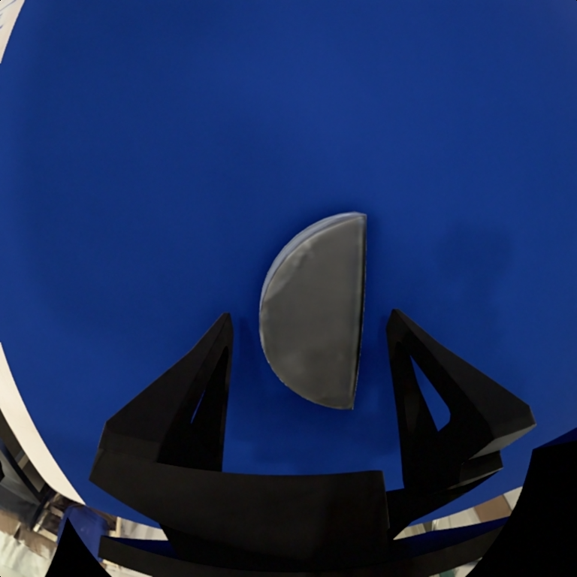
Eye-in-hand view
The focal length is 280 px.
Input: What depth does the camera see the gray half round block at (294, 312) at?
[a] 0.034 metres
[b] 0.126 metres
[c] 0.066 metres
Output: b
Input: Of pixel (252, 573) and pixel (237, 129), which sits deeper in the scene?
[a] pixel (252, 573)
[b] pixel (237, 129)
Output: b
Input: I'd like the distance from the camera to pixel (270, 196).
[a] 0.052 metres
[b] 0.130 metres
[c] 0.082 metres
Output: b
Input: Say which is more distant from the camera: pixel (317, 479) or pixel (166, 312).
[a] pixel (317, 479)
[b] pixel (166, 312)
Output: b
